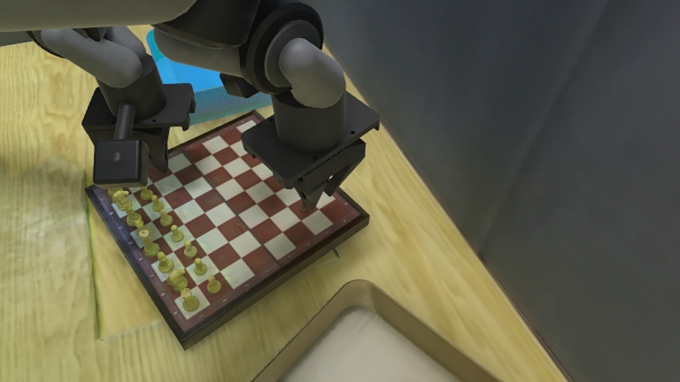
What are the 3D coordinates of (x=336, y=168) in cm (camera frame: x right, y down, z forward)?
(-0.3, -1.9, 36.7)

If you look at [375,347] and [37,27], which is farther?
[375,347]

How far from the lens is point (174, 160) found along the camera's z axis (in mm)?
552

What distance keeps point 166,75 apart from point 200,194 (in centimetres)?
27.5

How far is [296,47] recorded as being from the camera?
249 mm

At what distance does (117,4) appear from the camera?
0.491ft

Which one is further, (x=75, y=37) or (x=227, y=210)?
(x=227, y=210)

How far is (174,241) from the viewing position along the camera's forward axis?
47.3cm

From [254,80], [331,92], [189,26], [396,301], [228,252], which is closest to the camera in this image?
[189,26]

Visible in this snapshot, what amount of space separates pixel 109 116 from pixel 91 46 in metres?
0.090

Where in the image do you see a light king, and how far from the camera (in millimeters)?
[152, 249], 458 millimeters

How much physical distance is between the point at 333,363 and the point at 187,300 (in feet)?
0.490

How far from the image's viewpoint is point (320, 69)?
0.266 meters

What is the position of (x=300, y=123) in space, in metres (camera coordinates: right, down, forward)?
(-0.029, -0.049, 0.323)

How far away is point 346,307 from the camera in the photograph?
0.450 meters

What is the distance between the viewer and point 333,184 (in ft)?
1.388

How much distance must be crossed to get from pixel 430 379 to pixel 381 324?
2.65 inches

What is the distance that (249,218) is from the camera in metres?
0.498
